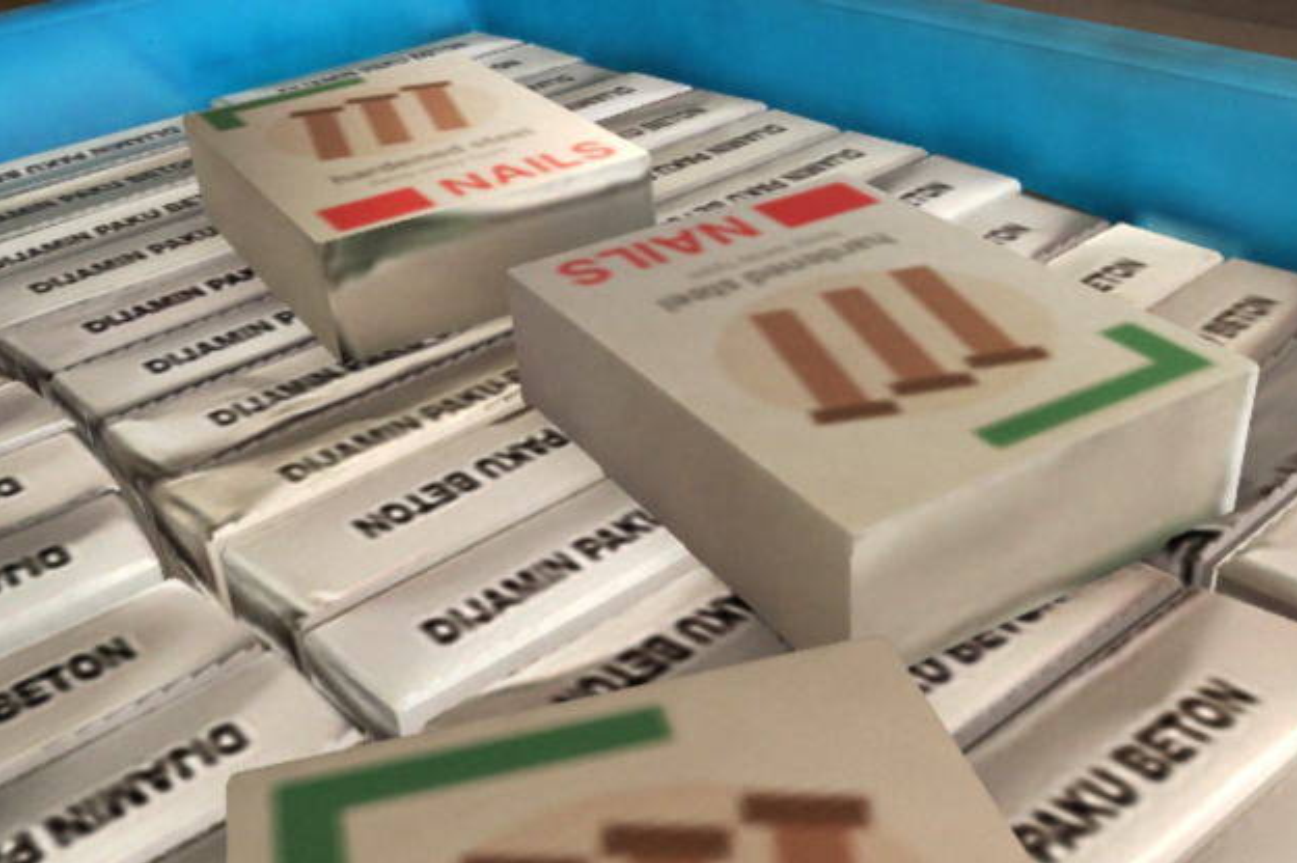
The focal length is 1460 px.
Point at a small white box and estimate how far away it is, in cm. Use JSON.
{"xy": [1046, 434], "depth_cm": 18.1}
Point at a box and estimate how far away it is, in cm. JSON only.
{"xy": [492, 181], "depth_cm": 26.9}
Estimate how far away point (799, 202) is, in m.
0.251
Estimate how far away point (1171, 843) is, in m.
0.155
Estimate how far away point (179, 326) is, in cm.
28.1
